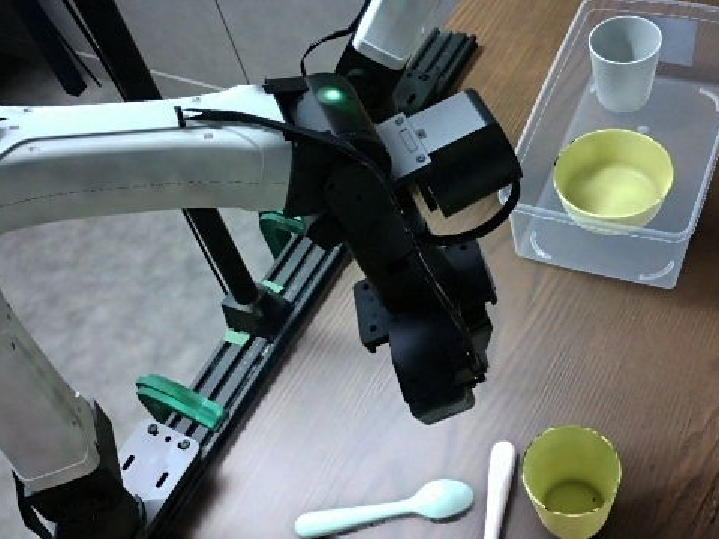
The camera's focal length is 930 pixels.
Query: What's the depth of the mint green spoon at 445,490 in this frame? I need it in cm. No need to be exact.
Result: 81
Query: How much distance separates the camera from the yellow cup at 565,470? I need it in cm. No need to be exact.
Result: 79
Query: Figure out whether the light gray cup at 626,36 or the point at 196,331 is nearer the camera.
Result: light gray cup at 626,36
